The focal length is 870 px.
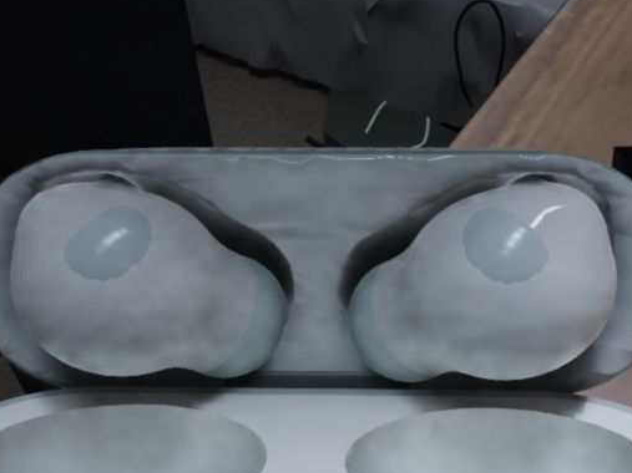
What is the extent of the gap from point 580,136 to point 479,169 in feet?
0.691

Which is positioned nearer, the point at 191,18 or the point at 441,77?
the point at 441,77

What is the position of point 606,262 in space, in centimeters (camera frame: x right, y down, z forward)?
(2.2, 0.2, 6.4)

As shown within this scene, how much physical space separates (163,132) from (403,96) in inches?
41.27

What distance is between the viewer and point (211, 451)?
7.4 centimetres

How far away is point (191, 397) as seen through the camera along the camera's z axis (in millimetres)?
74

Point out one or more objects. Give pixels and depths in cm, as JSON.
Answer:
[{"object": "earbud", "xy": [226, 313], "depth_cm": 7.0}]

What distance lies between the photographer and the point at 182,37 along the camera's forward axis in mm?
529

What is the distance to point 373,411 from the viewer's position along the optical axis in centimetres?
7.1

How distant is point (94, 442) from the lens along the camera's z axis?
2.94 inches

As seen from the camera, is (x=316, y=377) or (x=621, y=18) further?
(x=621, y=18)

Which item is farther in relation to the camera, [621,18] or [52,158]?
[621,18]

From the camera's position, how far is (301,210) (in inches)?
2.91

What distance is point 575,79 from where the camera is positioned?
28.9 cm

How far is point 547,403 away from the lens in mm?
72

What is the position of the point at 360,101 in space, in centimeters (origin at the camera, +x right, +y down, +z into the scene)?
(8.2, -24.7, 159.7)

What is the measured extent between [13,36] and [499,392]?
0.396m

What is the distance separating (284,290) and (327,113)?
1.515m
